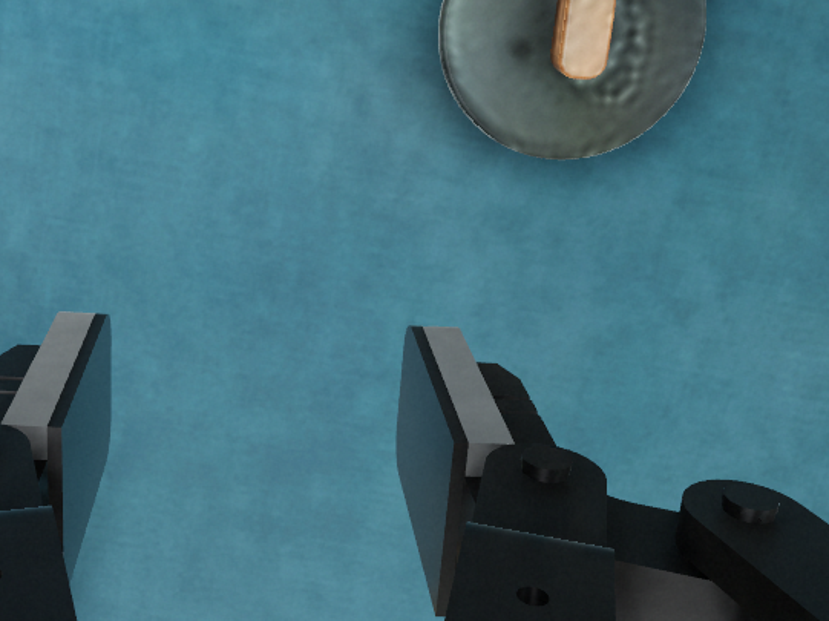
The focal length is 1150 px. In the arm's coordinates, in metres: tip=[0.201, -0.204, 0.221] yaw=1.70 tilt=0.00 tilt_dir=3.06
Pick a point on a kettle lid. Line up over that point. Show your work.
Kettle lid: pixel (598, 52)
Where the gripper would land: (257, 154)
Gap right in the image ≈ 0.077 m
Gap up in the image ≈ 0.032 m
Image right, in the arm's axes = (cos(yaw), sin(yaw)) = (cos(1.70), sin(1.70)) = (-0.129, 0.992)
Image up, in the arm's axes = (-sin(yaw), cos(yaw)) = (-0.992, -0.129)
Move = gap right × image right + gap up × image up = 0.077 × (-0.129, 0.992) + 0.032 × (-0.992, -0.129) = (-0.042, 0.072) m
Goal = tip + move = (0.201, -0.204) + (-0.042, 0.072) = (0.159, -0.132) m
Distance to move = √((-0.042)² + 0.072²) = 0.083 m
Lined up to begin with (within 0.02 m)? 0.083 ≥ 0.02, so no
